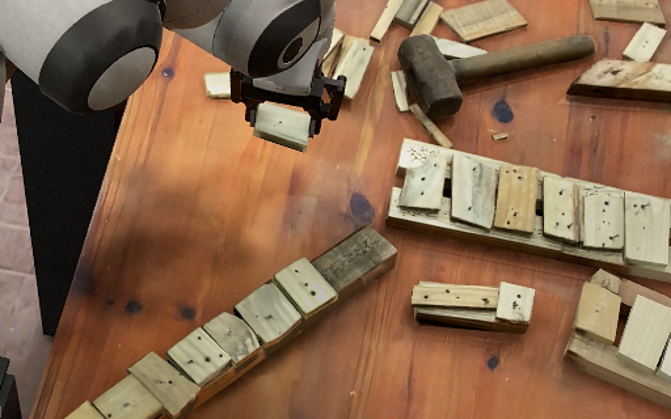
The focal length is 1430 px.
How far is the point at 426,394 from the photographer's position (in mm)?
1663

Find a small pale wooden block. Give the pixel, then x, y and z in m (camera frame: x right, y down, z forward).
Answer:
[270,118], at (-0.080, -0.112, 1.755)

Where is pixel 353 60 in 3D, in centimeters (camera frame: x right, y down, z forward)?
(2.3, -19.7, 190.0)

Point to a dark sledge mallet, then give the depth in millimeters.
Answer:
[433, 97], 1847 millimeters

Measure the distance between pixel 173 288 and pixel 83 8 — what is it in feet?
2.209

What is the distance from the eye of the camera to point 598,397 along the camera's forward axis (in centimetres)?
168.6

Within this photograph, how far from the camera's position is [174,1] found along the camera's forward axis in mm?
1202

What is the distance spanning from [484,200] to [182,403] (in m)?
0.470

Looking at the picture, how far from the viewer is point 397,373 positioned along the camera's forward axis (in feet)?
5.493

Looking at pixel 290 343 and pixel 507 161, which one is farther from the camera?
pixel 507 161

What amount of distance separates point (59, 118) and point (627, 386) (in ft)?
2.758

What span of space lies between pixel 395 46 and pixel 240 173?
0.303 meters

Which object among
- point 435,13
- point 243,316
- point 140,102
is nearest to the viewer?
point 243,316

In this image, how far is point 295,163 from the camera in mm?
1823

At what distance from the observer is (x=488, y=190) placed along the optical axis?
179.2cm

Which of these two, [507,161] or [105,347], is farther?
[507,161]

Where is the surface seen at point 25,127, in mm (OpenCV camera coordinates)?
(-431, -114, 1992)

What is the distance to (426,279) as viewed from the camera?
1749mm

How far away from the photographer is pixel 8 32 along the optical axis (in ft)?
3.583
